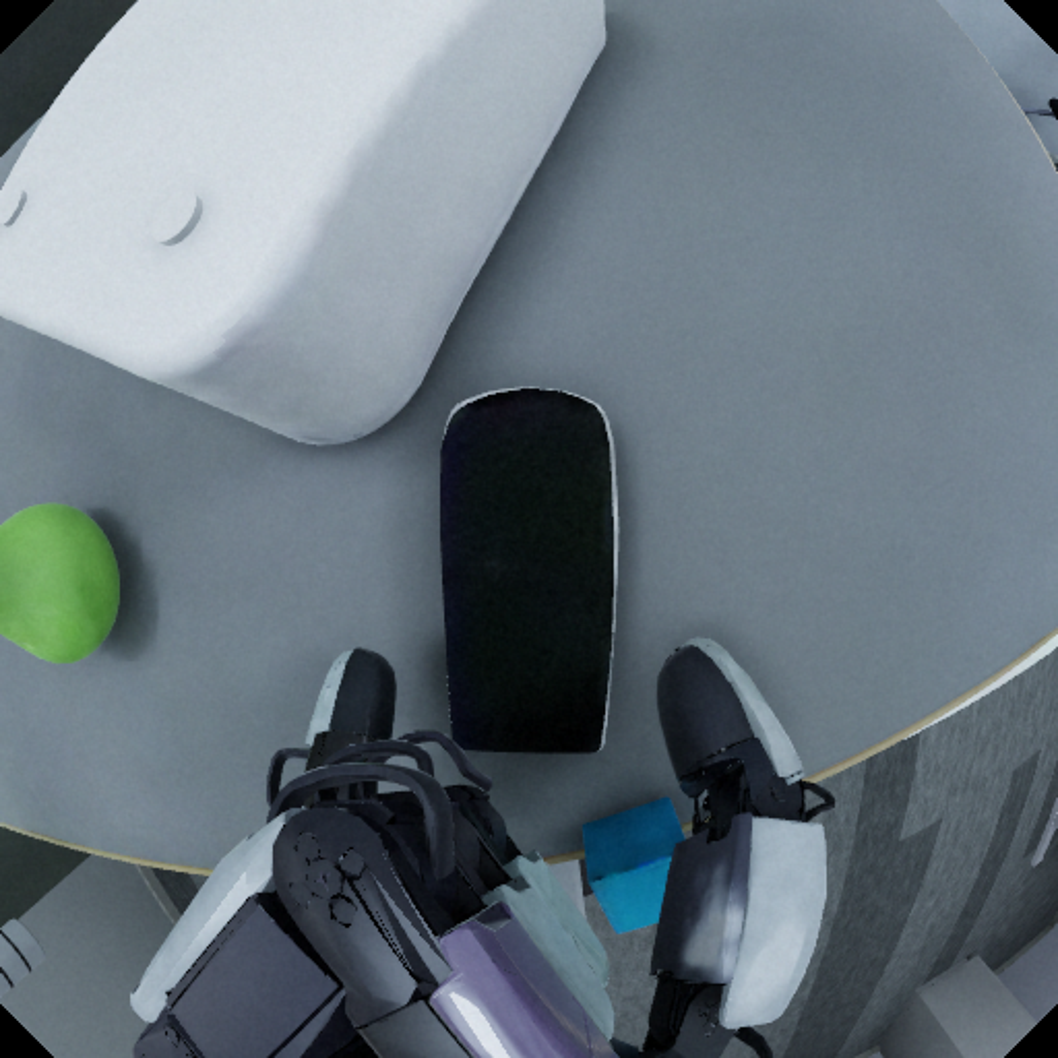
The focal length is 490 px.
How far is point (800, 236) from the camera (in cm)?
16.4
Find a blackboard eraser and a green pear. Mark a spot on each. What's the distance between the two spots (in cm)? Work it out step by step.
Blackboard eraser: at (550, 476), depth ≈ 14.4 cm
Green pear: at (48, 548), depth ≈ 12.9 cm
Gap in the image plane ≈ 20.0 cm
Depth gap = 14.4 − 12.9 = 1.5 cm
Distance = √(gap in the image plane² + depth gap²) = √(20.0² + 1.5²) = 20.1 cm
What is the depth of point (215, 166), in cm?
7.6
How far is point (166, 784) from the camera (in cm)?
18.7
